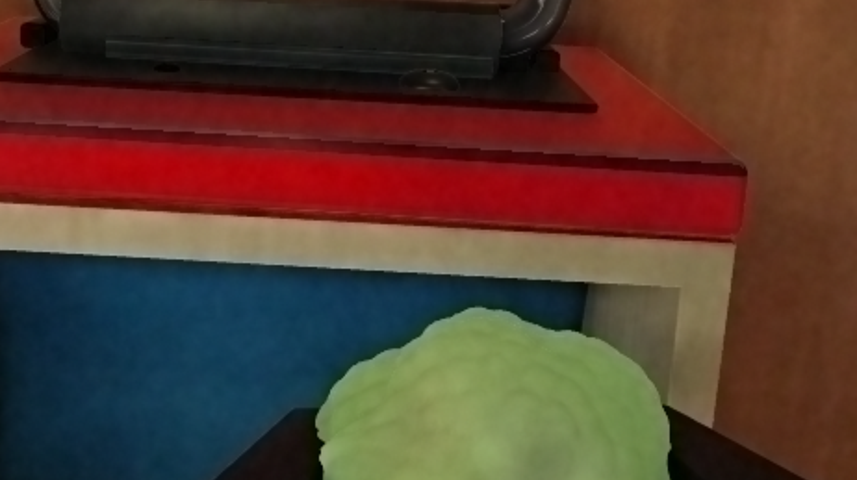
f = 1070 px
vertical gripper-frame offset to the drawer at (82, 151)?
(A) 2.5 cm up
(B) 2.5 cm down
(A) 2.5 cm up
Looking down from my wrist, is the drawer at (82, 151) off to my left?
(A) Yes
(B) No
(A) Yes
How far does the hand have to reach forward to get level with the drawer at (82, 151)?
2.5 cm.
